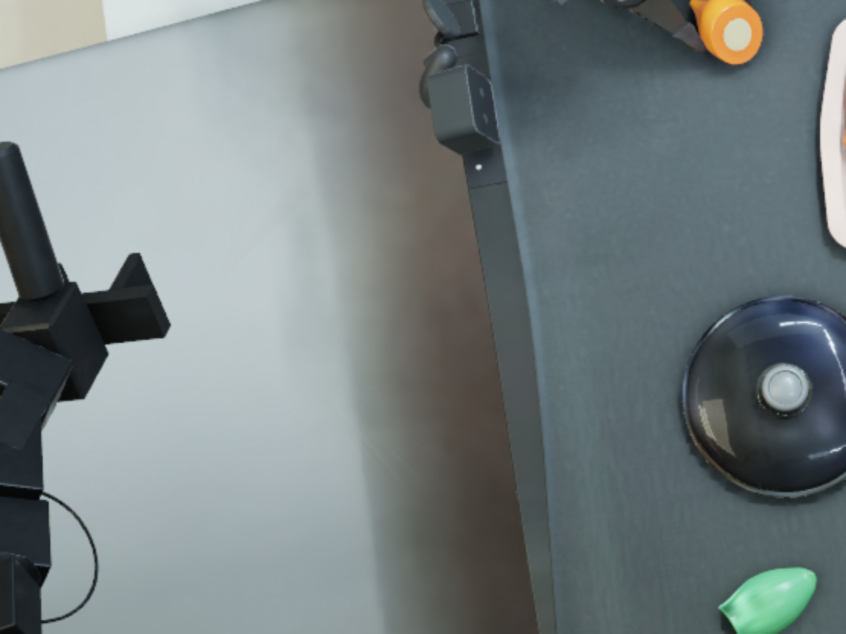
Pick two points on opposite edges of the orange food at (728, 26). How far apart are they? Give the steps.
True span ~ 3.8 cm
Opposite edges: (701, 36), (758, 17)
Span in pixels = sqrt((758 - 701)**2 + (36 - 17)**2) = 60 px
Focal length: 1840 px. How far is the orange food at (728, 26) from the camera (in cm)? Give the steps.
Depth = focal length * true span / span in pixels = 1840 * 3.8 / 60 = 116.5 cm
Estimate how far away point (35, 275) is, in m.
0.94
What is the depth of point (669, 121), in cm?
114.3
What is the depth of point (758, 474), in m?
1.08
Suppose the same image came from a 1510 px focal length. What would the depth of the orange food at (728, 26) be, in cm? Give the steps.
Depth = focal length * true span / span in pixels = 1510 * 3.8 / 60 = 95.6 cm
